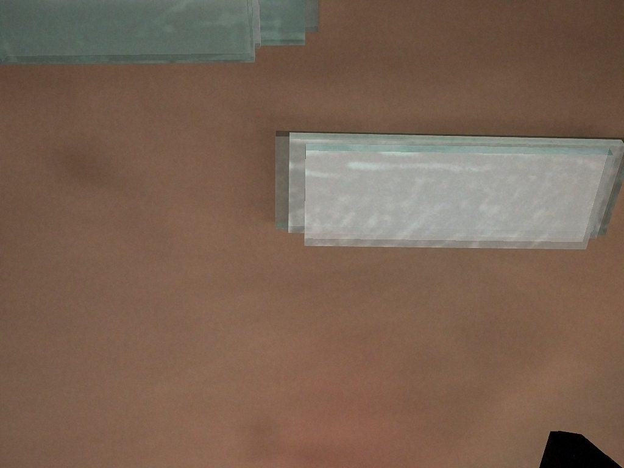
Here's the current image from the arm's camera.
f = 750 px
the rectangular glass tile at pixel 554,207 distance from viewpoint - 18.2 centimeters.
